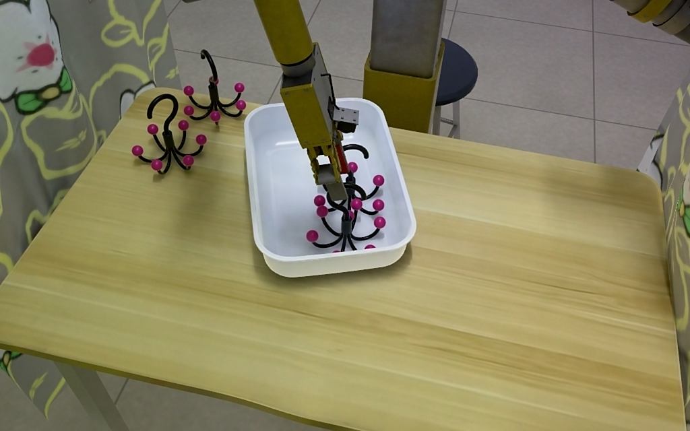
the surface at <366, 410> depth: 87 centimetres
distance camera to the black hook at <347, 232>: 102 centimetres
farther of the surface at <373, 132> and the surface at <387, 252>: the surface at <373, 132>
